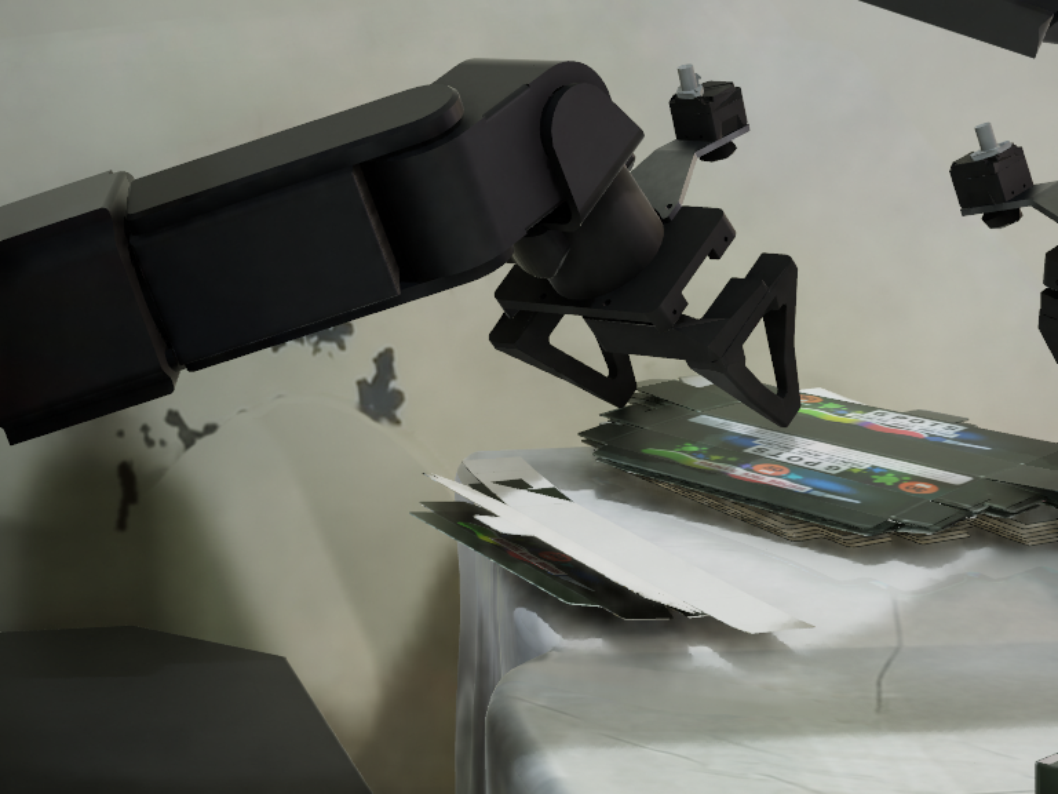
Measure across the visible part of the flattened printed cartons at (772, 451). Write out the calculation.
Real span ≈ 20.1 cm
Edges: (596, 426), (1015, 486)
Span in pixels = √((1015 - 596)² + (486 - 426)²) = 423 px
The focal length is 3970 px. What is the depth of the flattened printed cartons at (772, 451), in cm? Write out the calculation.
Depth = focal length × real span / span in pixels = 3970 × 20.1 / 423 = 188.6 cm
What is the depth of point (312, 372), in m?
1.932
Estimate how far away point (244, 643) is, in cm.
195.5
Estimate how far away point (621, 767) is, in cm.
150.0
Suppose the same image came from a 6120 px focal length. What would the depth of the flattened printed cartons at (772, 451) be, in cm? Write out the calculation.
Depth = focal length × real span / span in pixels = 6120 × 20.1 / 423 = 290.8 cm
